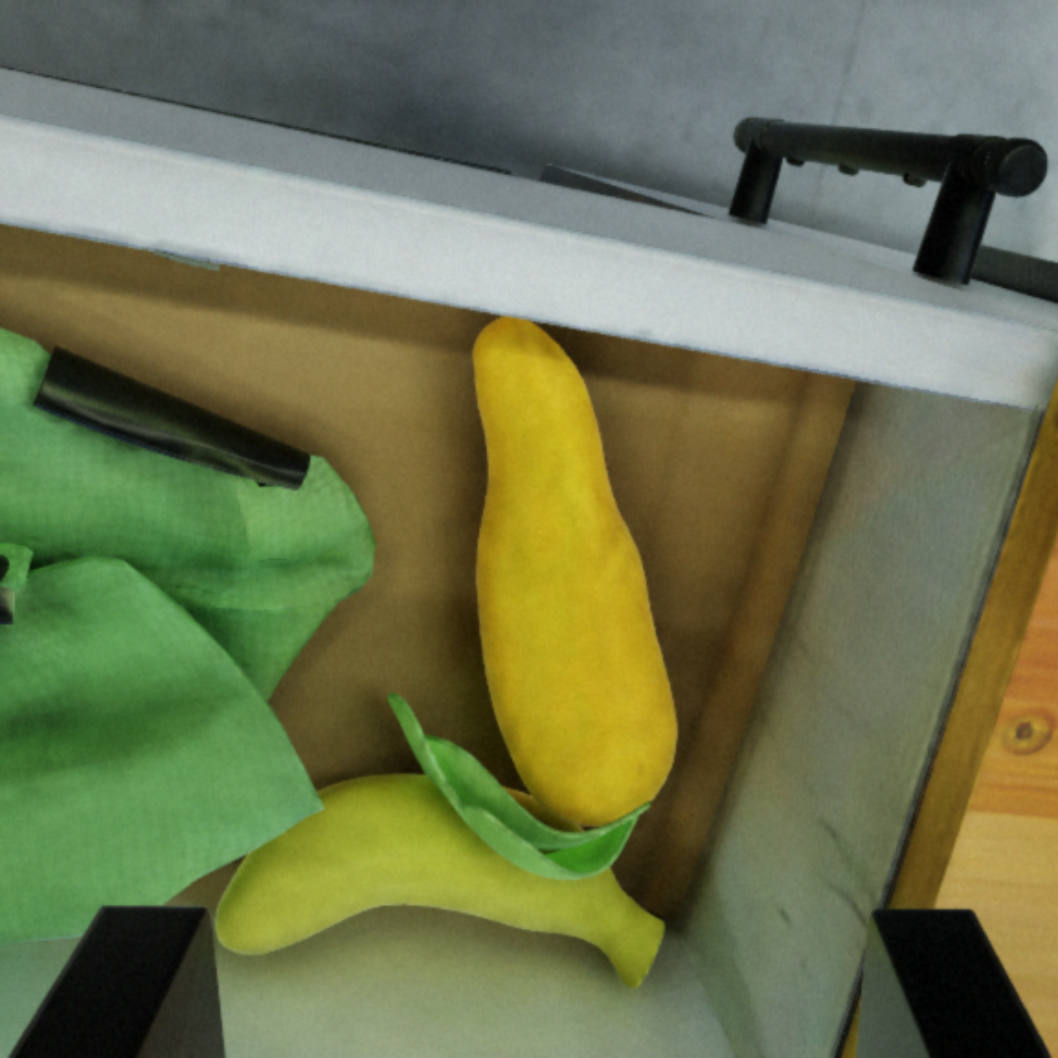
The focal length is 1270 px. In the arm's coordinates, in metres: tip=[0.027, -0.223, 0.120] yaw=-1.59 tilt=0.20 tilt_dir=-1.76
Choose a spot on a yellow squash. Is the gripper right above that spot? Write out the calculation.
Yellow squash: at (555, 551)
Spot straight below the gripper: (385, 418)
Offset right in the image ≈ 0.027 m
Offset up in the image ≈ -0.017 m
Image right, in the arm's axes = (cos(yaw), sin(yaw)) = (cos(-1.59), sin(-1.59)) = (-0.019, -1.000)
Image up, in the arm's axes = (-sin(yaw), cos(yaw)) = (1.000, -0.019)
Move = offset right * image right + offset up * image up = 0.027 * (-0.019, -1.000) + (-0.017) * (1.000, -0.019) = (-0.018, -0.027) m
New position = tip + move = (0.027, -0.223) + (-0.018, -0.027) = (0.009, -0.250) m
Distance to move = sqrt((-0.018)^2 + (-0.027)^2) = 0.032 m
Lined up (within 0.02 m)? 0.032 >= 0.02, so no
